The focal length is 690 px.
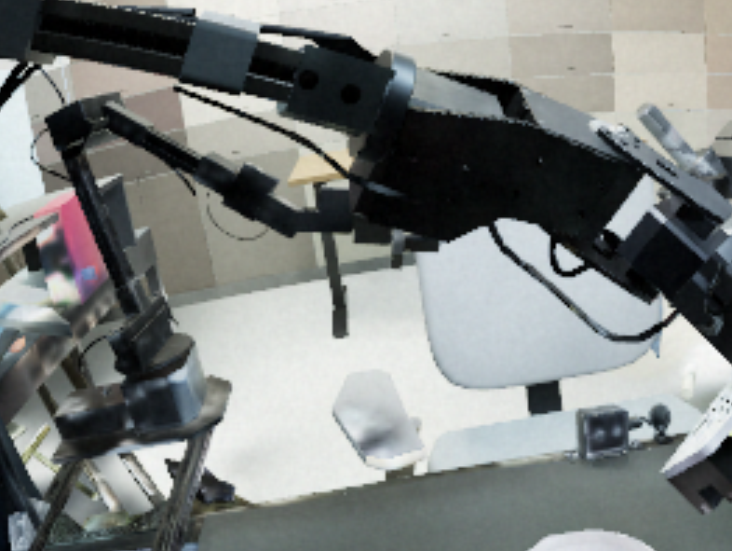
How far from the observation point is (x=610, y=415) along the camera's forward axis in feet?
1.98

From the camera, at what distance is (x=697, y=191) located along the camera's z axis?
0.28 meters

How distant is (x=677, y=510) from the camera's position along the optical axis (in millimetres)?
517

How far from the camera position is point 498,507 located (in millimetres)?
572

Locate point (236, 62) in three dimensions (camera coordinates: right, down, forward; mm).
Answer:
(-47, -76, 236)

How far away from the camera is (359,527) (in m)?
0.58

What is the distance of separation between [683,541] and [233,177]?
0.55 meters

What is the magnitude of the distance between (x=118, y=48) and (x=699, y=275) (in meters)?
0.24

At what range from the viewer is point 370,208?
11.26 inches

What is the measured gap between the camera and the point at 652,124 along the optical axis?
0.65 metres

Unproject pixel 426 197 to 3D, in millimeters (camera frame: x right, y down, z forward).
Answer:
(24, -32, 281)

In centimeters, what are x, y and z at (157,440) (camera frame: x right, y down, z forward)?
(-24.2, 17.8, 74.9)

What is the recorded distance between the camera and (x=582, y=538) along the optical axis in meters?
0.48

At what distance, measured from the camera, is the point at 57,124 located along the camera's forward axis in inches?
26.17
